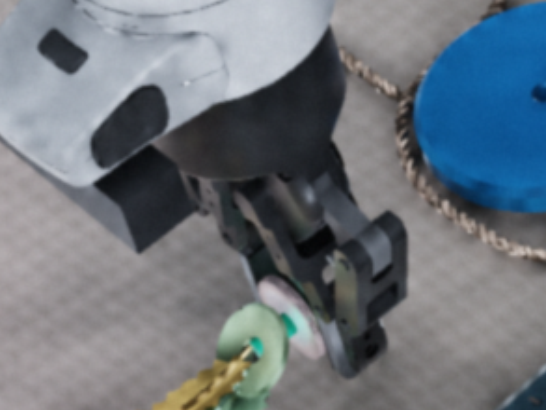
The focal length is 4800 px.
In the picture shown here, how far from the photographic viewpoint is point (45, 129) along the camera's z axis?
1625mm

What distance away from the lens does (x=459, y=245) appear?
184.8 cm

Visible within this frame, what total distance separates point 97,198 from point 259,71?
0.230 feet

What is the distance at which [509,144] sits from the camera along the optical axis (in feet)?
6.10

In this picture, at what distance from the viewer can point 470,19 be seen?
1.93 m

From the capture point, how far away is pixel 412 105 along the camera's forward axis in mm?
1903

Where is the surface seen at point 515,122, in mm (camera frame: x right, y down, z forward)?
(94, -32, 1865)

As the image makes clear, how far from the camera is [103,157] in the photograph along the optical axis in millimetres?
1627

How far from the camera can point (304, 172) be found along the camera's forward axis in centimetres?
168.9

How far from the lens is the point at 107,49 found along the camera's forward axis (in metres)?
1.63

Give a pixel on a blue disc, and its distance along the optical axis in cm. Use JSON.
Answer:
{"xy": [517, 135], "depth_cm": 186.1}

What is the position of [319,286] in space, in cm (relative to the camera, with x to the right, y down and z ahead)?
(1.7, 2.9, 173.7)
